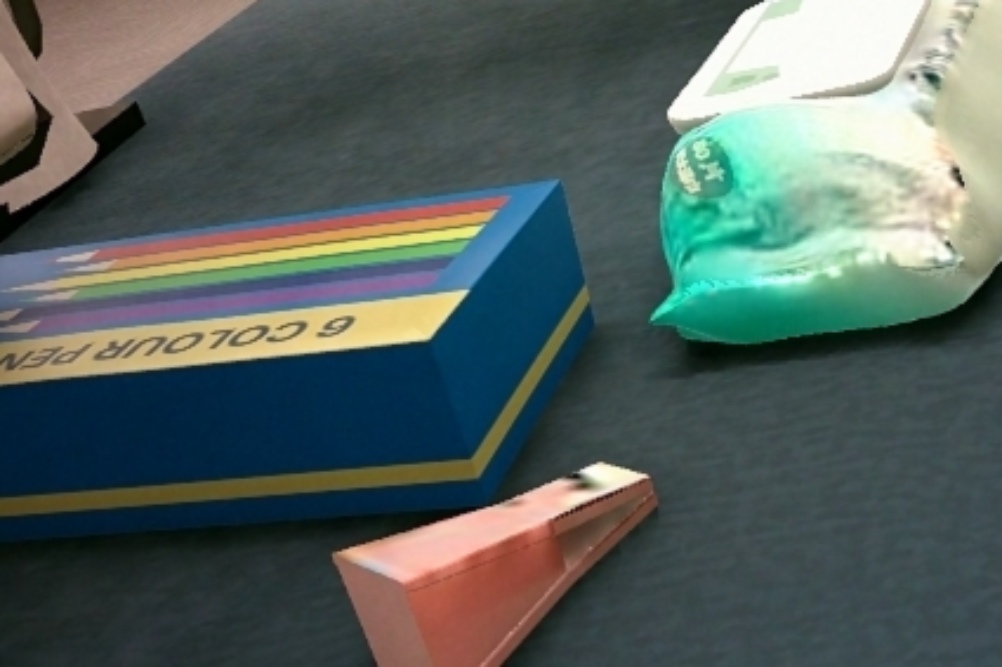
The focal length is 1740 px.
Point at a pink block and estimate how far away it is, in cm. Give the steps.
Pixel: (467, 588)
Endpoints: (487, 507), (530, 632)
Size in pixels = sqrt((530 - 487)**2 + (632 - 507)**2) = 132 px
True size ~ 3.1 cm
Distance from the camera = focal length * true size / size in pixels = 1740 * 3.1 / 132 = 40.9 cm
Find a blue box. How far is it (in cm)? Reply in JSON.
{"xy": [442, 368], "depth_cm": 43.4}
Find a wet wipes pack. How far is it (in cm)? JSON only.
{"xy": [956, 144], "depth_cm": 49.6}
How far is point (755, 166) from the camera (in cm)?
48.8
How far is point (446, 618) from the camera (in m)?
0.370
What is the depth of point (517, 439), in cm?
47.0
